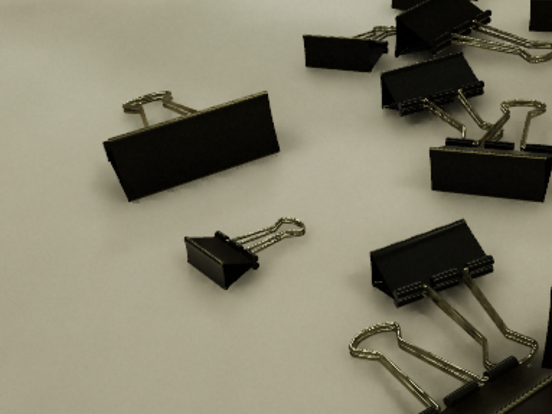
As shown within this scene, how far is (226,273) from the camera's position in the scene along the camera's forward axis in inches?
7.54

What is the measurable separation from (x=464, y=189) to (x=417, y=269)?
0.047 meters

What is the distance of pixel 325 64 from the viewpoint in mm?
315

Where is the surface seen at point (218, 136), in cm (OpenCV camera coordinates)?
(-1.9, -2.3, 24.3)

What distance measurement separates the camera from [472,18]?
12.47 inches

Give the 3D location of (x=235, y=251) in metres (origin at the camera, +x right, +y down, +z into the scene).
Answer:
(-0.011, 0.012, 0.195)

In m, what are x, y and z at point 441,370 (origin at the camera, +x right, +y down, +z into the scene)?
(0.034, 0.033, 0.146)

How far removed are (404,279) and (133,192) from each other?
10.4 cm

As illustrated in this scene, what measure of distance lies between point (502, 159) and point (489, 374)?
0.078m

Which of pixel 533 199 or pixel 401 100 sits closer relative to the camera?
pixel 533 199

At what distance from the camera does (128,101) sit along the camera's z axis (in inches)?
12.13

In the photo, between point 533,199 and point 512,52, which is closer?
point 533,199

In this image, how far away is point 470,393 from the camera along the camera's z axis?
0.135 meters

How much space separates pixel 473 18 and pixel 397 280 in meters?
0.184

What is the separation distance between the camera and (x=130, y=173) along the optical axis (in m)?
0.236

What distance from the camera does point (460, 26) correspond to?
12.04 inches

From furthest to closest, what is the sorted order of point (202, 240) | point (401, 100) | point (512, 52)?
point (512, 52) > point (401, 100) > point (202, 240)

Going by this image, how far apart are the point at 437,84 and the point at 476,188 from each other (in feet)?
0.215

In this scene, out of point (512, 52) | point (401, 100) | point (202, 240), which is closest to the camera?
point (202, 240)

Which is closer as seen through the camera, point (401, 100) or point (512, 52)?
point (401, 100)

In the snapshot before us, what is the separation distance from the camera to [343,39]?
0.304 m

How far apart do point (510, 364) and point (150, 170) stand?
138mm

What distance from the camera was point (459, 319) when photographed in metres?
0.157
